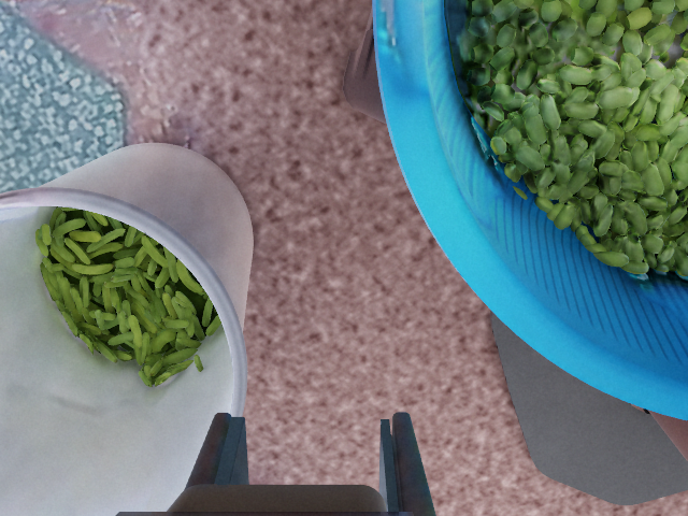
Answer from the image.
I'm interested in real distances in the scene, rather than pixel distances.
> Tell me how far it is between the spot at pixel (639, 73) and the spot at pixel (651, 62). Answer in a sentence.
The Euclidean distance from the spot at pixel (639, 73) to the spot at pixel (651, 62) measures 0.9 cm.
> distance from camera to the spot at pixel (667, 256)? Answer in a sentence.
The camera sees the spot at pixel (667, 256) at a depth of 43.2 cm.
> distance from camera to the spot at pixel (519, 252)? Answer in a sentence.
As far as I can tell, the spot at pixel (519, 252) is 36.7 cm from the camera.
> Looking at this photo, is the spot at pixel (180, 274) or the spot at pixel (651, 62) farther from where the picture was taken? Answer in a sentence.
When the spot at pixel (180, 274) and the spot at pixel (651, 62) are compared by camera distance, the farther is the spot at pixel (180, 274).
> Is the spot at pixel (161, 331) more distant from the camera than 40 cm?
Yes.
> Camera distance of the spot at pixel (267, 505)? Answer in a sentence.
Seen from the camera, the spot at pixel (267, 505) lies at a depth of 7.3 cm.
